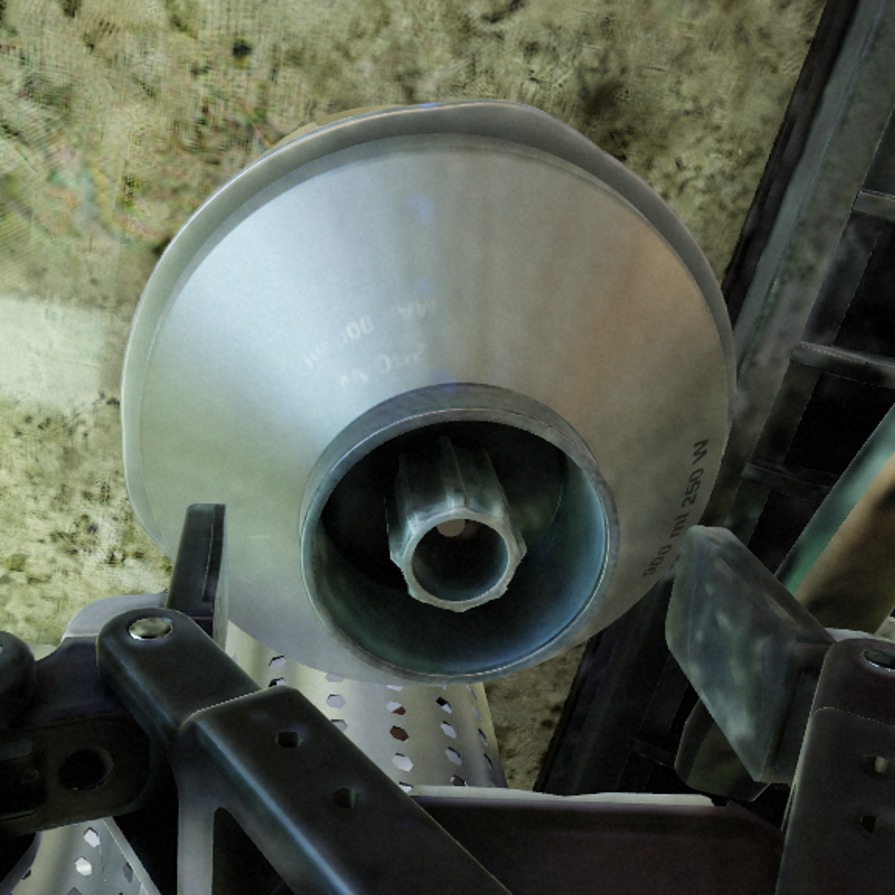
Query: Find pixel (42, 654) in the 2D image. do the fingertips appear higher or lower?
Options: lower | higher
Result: higher
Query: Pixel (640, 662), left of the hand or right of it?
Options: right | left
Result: right
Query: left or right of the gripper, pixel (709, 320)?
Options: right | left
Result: right
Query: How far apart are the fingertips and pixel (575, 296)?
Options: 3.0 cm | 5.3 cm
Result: 5.3 cm
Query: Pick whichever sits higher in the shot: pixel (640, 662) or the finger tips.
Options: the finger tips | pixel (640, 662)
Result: the finger tips
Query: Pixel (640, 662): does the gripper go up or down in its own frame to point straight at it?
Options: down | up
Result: down
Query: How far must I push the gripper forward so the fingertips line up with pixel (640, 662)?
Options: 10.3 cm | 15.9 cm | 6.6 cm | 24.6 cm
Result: 15.9 cm
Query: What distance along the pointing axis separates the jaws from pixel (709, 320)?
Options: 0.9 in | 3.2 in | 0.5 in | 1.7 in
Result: 1.7 in
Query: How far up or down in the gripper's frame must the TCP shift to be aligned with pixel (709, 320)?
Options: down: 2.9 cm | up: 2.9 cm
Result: up: 2.9 cm
